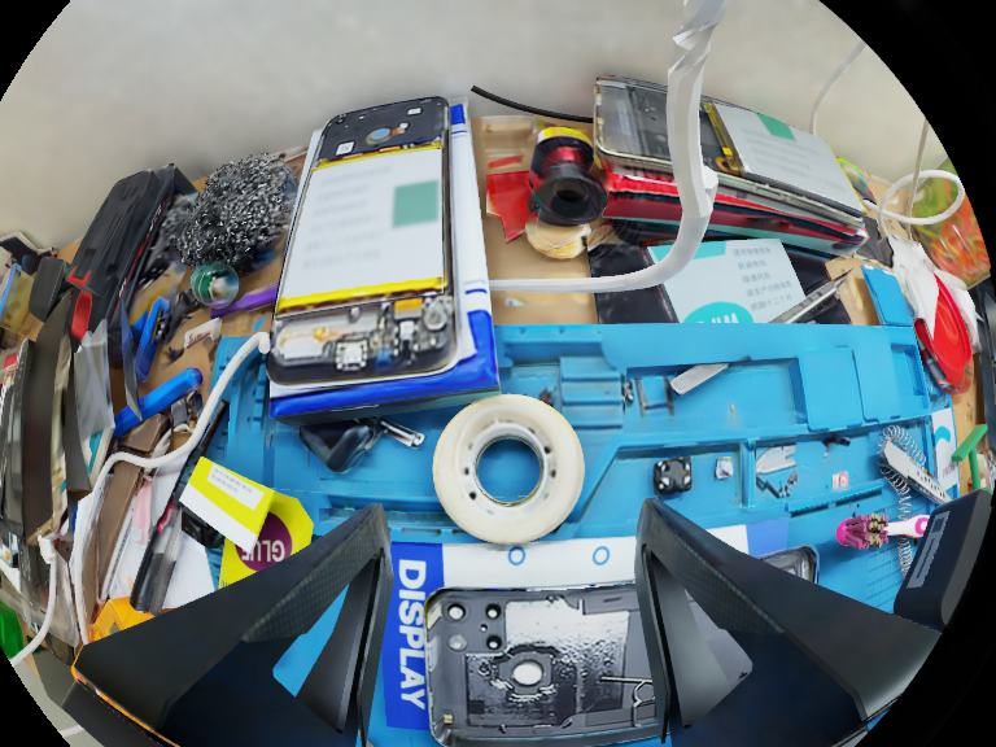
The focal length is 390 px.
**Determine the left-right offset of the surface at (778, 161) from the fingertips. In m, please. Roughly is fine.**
0.14 m right.

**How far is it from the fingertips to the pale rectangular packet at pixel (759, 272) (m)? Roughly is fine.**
Estimated at 0.17 m.

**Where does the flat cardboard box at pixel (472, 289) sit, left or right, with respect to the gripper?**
left

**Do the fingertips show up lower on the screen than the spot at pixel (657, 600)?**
No.

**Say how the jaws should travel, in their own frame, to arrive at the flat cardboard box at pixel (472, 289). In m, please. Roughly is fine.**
Move the gripper 0.01 m left, 0.05 m up and 0.07 m forward.

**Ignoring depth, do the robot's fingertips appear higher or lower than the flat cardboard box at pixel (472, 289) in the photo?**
The robot's fingertips are lower in the photo.

